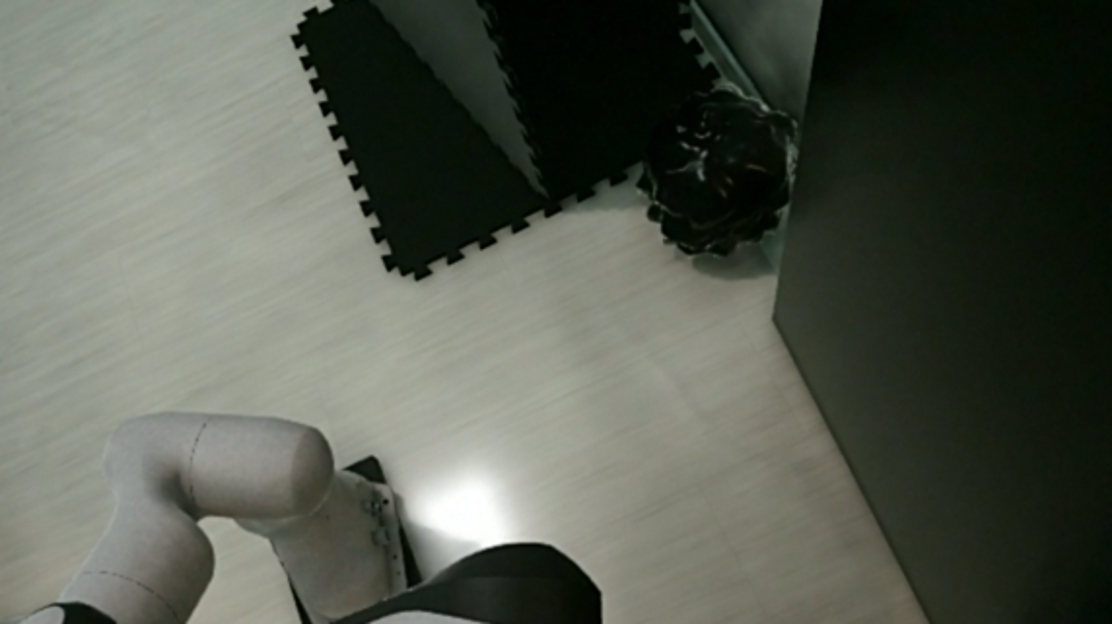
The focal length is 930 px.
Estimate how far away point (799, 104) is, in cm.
124.6
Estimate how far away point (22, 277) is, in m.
1.622
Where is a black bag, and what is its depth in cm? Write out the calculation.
Location: (714, 152)
Endpoints: (681, 250), (752, 98)
Span in the image = sqrt((752 - 681)**2 + (250 - 98)**2) = 168 px
True span ~ 22.1 cm
Depth = focal length * true span / span in the image = 930 * 22.1 / 168 = 122.3 cm
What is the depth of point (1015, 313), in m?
0.614
